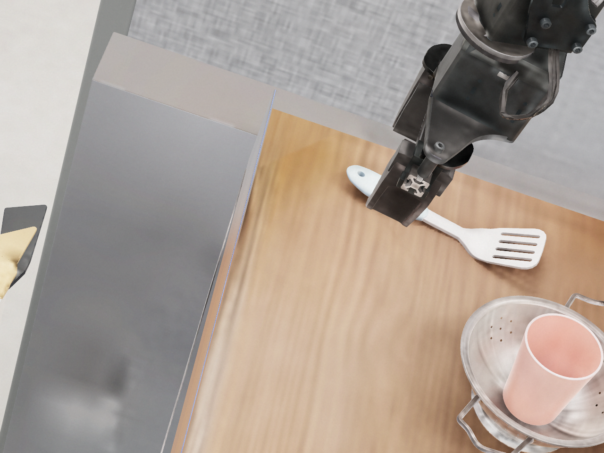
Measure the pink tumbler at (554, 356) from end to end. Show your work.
Actual span ≈ 6.0 cm
Endpoints: (507, 408), (584, 324)
Span in the image = √((584 - 507)² + (408 - 324)²) = 114 px
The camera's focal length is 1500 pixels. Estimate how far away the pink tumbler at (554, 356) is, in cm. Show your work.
Depth = focal length × actual span / span in the image = 1500 × 6.0 / 114 = 78.9 cm
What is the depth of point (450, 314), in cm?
84.6
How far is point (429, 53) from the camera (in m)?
0.744
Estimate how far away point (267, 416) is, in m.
0.764
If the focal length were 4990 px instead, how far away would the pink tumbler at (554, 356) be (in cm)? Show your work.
Depth = focal length × actual span / span in the image = 4990 × 6.0 / 114 = 262.6 cm
